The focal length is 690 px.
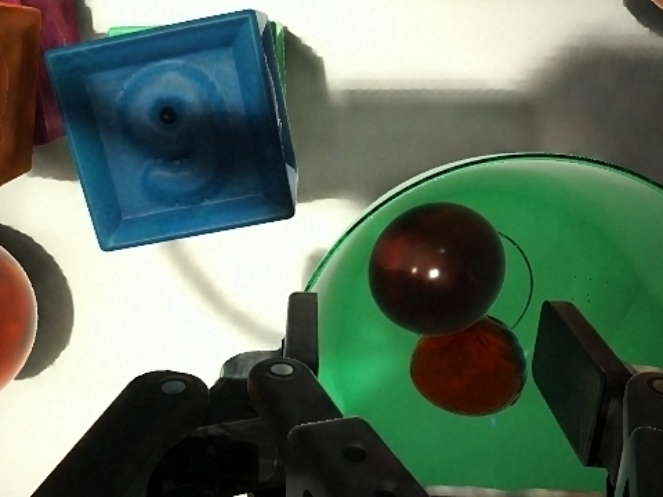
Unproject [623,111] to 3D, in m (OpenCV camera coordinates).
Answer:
(0.118, -0.056, 0.285)

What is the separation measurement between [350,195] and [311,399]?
0.185m

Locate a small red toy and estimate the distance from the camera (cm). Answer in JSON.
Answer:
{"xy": [452, 365], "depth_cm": 27.0}

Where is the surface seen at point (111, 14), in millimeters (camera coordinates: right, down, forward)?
(-86, -92, 266)

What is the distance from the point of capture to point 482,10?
271mm

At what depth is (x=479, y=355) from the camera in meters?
0.269

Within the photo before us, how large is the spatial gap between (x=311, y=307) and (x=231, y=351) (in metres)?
0.167

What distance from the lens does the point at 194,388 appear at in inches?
4.58

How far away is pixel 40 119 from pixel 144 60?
0.074 metres

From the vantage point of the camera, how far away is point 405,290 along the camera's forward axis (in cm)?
25.2

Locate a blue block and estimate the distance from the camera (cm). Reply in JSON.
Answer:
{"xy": [142, 115], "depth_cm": 17.5}

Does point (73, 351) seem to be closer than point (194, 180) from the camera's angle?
No

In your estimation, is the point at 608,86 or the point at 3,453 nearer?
the point at 608,86

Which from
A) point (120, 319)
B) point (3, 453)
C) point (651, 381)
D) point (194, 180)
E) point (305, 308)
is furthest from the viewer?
point (3, 453)

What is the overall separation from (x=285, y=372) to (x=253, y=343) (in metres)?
0.195

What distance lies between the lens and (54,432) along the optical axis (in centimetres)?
32.5

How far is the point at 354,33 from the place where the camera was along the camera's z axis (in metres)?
0.272

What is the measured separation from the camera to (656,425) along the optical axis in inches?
4.49

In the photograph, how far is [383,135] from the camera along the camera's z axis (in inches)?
11.21
